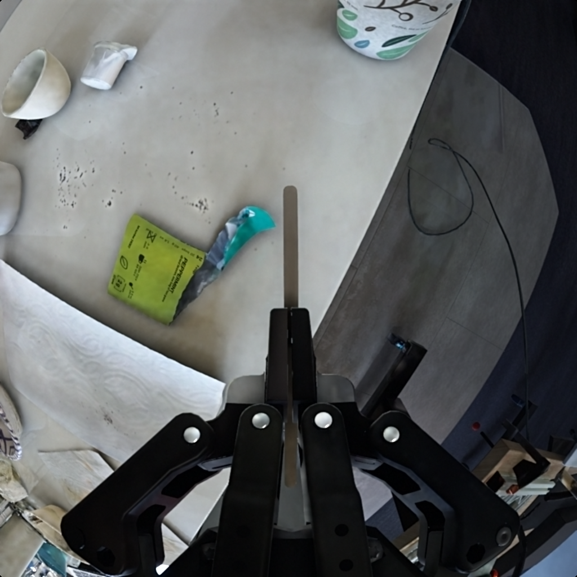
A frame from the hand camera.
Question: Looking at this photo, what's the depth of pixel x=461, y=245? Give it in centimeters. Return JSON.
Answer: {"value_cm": 101.5}

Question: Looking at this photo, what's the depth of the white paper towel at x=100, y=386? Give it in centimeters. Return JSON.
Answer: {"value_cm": 20.2}

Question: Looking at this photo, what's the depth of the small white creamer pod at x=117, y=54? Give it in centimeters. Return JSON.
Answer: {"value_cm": 12.9}

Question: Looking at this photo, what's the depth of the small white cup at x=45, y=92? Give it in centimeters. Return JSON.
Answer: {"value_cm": 11.8}

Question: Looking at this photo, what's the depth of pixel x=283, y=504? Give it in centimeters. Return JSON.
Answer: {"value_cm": 69.1}

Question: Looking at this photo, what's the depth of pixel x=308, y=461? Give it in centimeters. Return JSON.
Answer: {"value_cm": 6.0}

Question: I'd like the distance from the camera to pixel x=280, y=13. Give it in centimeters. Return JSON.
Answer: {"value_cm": 14.1}

